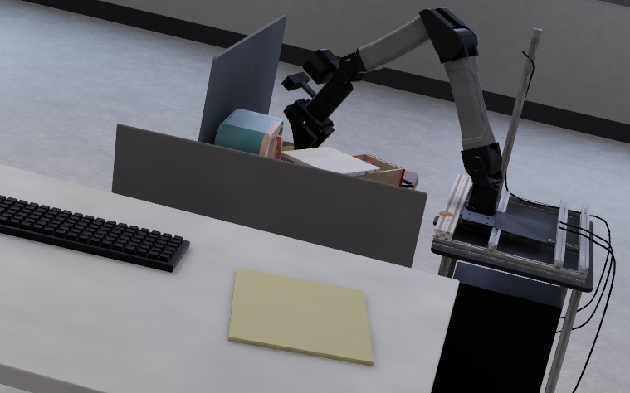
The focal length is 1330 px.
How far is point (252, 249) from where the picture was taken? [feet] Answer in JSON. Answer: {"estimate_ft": 7.4}
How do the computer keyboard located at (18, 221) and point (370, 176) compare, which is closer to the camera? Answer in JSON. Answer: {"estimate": "computer keyboard located at (18, 221)"}
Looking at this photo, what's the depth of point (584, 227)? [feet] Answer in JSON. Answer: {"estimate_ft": 9.8}
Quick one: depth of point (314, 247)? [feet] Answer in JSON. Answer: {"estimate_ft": 7.6}
